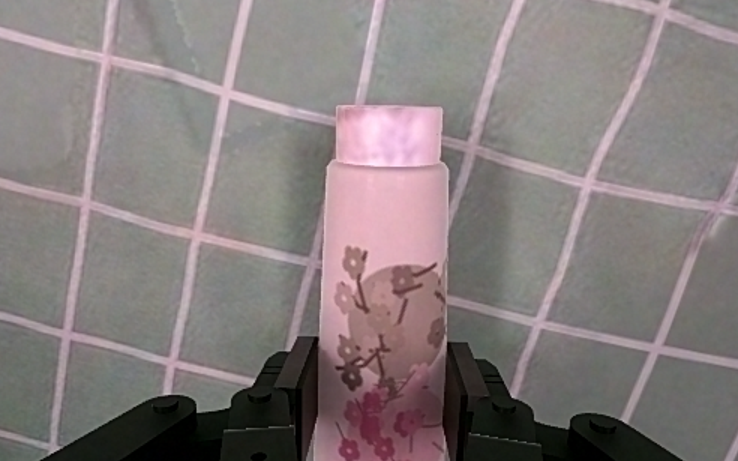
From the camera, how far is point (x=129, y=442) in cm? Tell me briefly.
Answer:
About 9.4 centimetres.
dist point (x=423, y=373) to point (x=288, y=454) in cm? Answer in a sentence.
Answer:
I'd say 6.2 centimetres.
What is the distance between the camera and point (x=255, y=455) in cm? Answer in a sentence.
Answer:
It's 8.4 centimetres away.
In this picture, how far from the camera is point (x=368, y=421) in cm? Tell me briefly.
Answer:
Somewhere near 14.3 centimetres.
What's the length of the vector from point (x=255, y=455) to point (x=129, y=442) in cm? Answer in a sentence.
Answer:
They're about 2.7 centimetres apart.
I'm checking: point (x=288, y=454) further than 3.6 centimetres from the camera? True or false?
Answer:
true
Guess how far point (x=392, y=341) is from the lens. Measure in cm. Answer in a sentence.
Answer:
Point (x=392, y=341) sits about 13.5 centimetres away.
